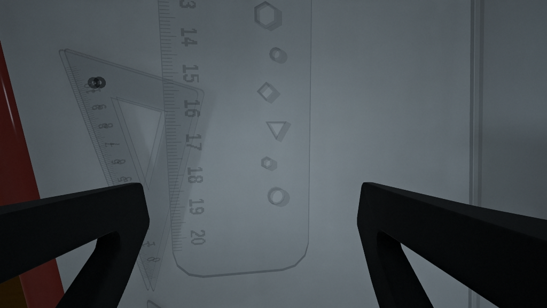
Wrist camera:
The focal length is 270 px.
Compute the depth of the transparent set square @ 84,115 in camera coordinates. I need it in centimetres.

~14.1 cm

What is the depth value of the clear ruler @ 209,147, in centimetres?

~8.2 cm

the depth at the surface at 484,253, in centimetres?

~3.4 cm

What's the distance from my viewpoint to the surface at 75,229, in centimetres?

~5.1 cm

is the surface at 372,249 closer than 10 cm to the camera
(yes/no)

yes

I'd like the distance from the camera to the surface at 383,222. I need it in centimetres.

~6.1 cm

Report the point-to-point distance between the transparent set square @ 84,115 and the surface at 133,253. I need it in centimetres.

~10.4 cm

